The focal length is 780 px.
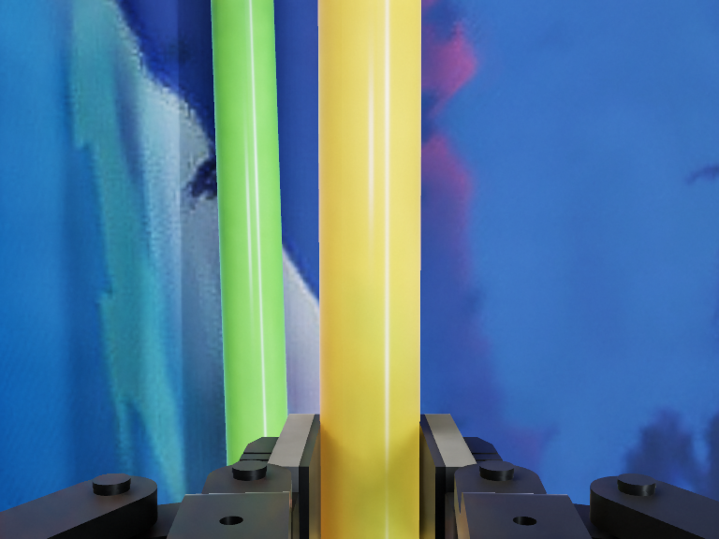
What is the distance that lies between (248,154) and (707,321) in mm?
155

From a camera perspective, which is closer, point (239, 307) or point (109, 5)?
point (239, 307)

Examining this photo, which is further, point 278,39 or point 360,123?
point 278,39

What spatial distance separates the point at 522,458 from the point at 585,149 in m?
0.10

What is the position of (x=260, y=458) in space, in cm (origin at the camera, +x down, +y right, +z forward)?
(3.3, -1.7, 13.7)

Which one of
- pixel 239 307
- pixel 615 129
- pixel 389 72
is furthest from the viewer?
pixel 615 129

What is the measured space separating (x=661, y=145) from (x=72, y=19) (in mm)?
194

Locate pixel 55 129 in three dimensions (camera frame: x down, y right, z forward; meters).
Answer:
(-0.046, -0.100, 0.256)

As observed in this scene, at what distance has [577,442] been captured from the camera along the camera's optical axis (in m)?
0.26

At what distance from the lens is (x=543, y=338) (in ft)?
0.83

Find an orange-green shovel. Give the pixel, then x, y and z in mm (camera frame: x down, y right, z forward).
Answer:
(236, 139), at (-38, -36, 228)

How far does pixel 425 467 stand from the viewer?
13.4cm

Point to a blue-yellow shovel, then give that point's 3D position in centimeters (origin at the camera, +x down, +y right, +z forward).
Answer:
(356,227), at (-0.7, -0.1, 13.7)

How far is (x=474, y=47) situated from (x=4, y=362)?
18.7cm

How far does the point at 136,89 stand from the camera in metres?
0.25

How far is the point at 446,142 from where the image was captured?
0.25 metres

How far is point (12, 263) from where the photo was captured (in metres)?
0.26

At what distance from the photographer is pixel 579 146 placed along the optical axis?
250 millimetres

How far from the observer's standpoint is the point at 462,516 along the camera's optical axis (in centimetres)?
9.2
